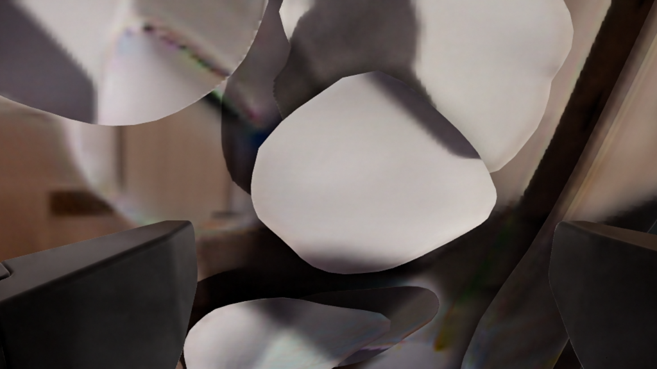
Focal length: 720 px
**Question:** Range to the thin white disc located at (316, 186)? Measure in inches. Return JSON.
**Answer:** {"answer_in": 4.9}

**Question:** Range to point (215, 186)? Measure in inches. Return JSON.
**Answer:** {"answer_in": 5.3}

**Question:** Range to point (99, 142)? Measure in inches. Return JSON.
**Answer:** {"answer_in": 4.9}

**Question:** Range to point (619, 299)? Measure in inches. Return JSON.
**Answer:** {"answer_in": 3.4}

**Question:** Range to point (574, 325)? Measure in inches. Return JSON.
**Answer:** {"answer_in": 3.9}

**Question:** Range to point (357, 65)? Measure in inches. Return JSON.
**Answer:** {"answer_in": 4.6}

